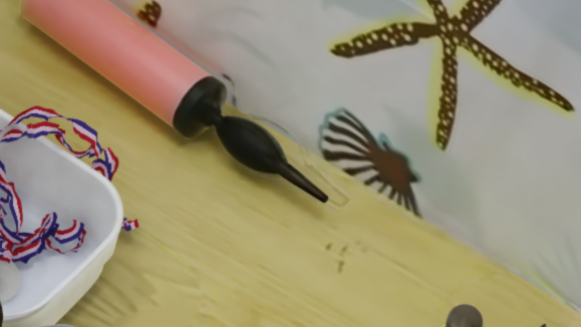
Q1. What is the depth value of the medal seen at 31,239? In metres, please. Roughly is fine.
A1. 2.7 meters.

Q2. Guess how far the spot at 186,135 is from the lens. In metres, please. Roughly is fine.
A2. 2.7 meters.

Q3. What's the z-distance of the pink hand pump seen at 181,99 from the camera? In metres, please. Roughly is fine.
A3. 2.7 meters.

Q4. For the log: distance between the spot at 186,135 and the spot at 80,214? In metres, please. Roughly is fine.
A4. 0.1 meters.

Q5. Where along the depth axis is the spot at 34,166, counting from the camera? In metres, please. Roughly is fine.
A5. 2.7 meters.

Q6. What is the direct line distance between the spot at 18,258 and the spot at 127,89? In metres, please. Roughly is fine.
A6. 0.2 meters.

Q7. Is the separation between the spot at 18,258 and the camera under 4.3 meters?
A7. Yes.

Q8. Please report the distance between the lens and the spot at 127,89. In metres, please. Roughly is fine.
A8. 2.8 meters.

